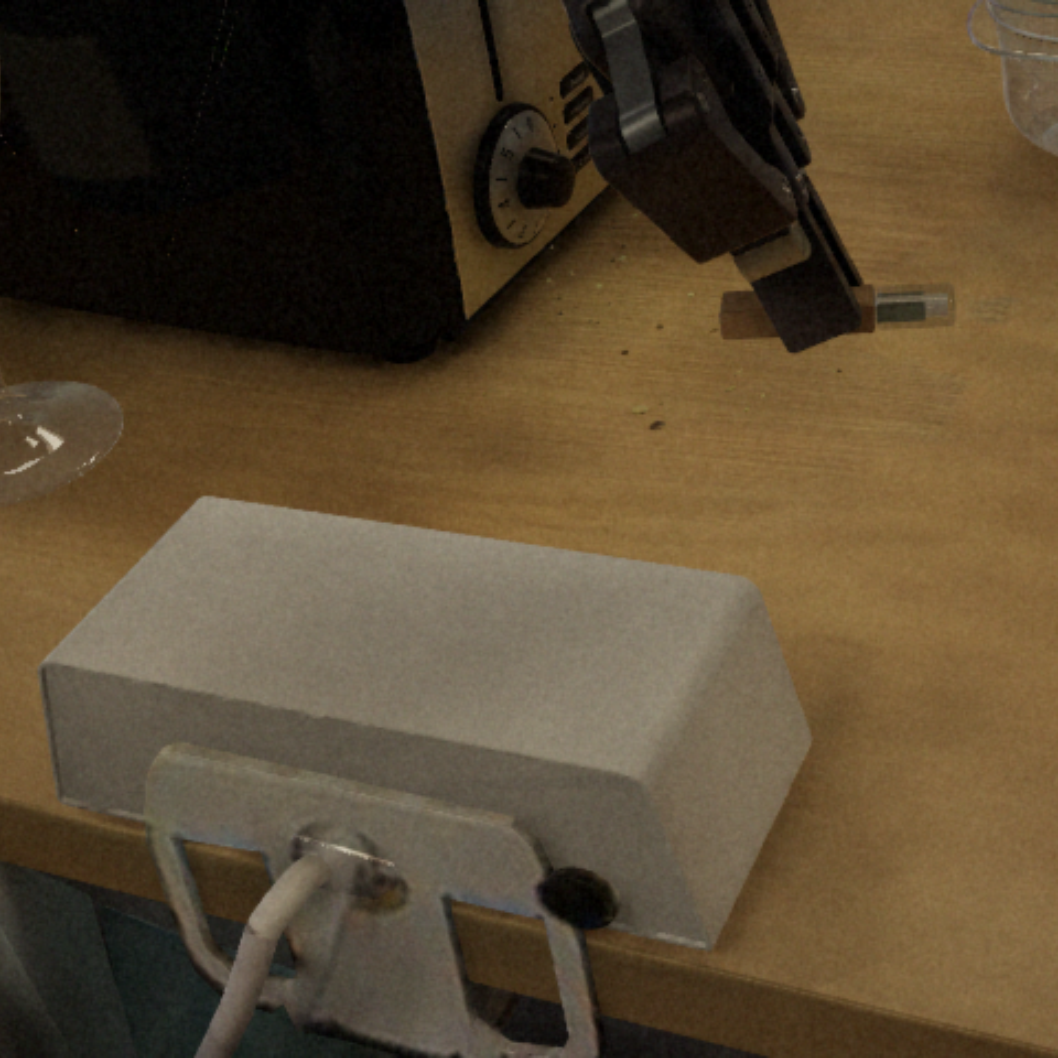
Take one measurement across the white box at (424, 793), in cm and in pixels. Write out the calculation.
Real size ≈ 18.9 cm
Edges: (48, 737), (762, 844)
Size in pixels = √((762 - 48)² + (844 - 737)²) = 722 px
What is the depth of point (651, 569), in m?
0.496
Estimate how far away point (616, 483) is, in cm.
62.9
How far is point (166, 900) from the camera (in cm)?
53.0
